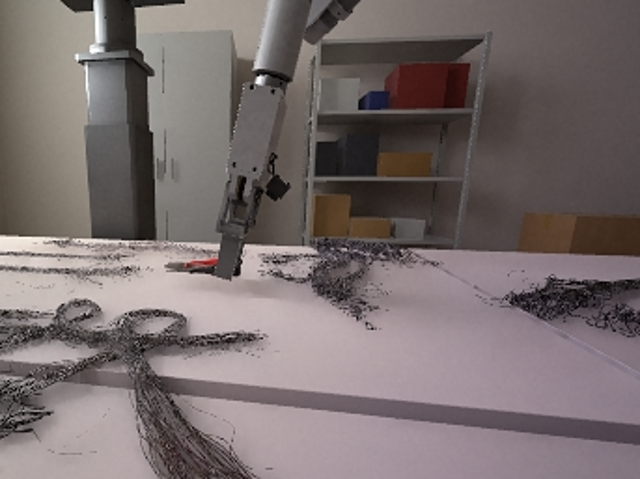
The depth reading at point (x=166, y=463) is 155 millimeters.
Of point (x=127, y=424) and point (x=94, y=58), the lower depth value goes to point (x=127, y=424).
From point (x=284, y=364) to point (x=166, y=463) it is 111 millimeters.
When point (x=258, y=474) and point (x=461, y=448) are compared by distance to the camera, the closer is point (x=258, y=474).
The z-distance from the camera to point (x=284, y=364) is 253 millimeters.
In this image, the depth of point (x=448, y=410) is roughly 234 millimeters.
